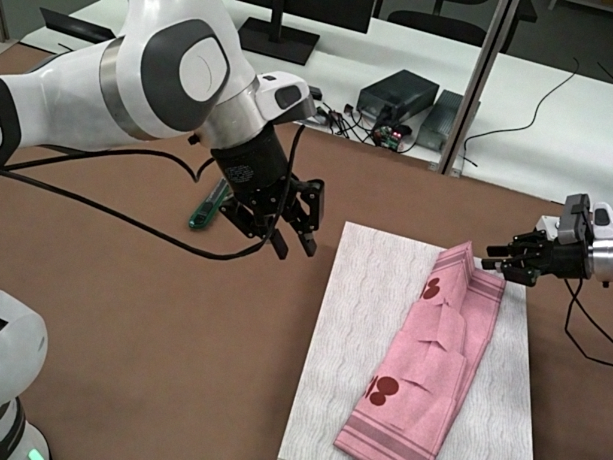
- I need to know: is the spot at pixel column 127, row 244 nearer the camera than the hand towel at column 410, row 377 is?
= No
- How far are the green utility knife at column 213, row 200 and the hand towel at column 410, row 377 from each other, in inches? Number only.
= 22.3
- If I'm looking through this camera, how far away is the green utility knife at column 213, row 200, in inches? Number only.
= 48.9
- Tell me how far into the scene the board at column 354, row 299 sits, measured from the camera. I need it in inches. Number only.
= 40.8
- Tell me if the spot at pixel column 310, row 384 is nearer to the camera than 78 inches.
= Yes
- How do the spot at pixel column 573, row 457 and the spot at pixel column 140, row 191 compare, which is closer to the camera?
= spot at pixel column 573, row 457
